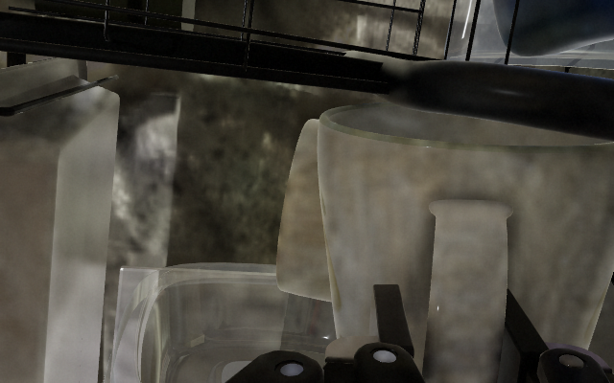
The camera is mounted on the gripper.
The point at (518, 356) has a depth from the camera of 13.2 cm.
The point at (80, 56) lies at a distance from the point at (363, 292) of about 11.1 cm.
The estimated depth of the point at (369, 155) from the camera is 17.6 cm.
The distance from the camera to the point at (363, 292) is 19.3 cm.
The image puts the point at (529, 169) at a depth of 16.0 cm.
Between the point at (550, 189) and the point at (190, 79), the one lying at greater depth is the point at (190, 79).
